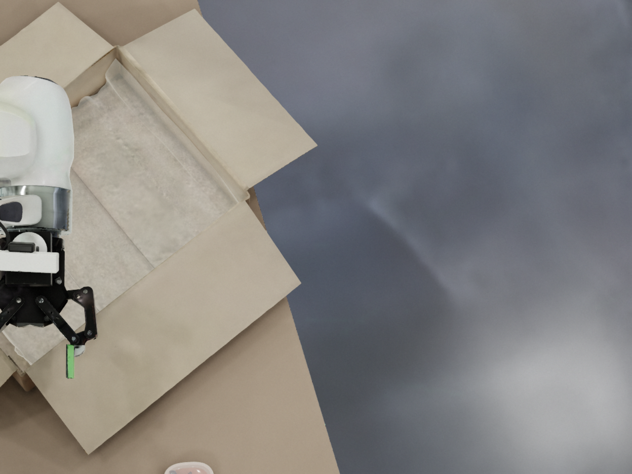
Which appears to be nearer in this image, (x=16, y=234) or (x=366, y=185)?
(x=16, y=234)

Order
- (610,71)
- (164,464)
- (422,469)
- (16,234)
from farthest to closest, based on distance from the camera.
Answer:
(610,71) > (422,469) > (164,464) > (16,234)

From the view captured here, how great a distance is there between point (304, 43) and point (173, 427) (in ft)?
4.219

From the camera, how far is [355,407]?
3.370 metres

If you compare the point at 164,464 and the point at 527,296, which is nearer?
the point at 164,464

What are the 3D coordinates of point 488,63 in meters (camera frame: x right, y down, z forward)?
(0.310, -0.312, 3.579)

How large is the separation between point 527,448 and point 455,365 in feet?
0.607

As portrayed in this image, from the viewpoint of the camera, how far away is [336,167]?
3499 millimetres

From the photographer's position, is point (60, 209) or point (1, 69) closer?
point (60, 209)

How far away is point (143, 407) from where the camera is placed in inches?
94.46

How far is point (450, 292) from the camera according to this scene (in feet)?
11.296

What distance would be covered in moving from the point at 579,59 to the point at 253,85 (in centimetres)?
122.0

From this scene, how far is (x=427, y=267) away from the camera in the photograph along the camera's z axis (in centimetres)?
345.4

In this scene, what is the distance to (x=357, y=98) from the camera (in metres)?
3.542

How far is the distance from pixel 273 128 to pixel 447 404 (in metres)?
1.026

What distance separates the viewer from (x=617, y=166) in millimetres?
3535

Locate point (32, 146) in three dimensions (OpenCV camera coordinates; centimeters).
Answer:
(-31.8, -10.1, 223.4)

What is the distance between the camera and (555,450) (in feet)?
11.057

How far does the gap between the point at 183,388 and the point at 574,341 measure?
3.802ft

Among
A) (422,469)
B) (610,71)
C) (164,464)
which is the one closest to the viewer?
(164,464)

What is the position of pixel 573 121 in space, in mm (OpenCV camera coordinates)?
(461, -206, 3555)

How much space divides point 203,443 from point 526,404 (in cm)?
108.6

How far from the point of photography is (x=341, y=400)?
337.2 centimetres
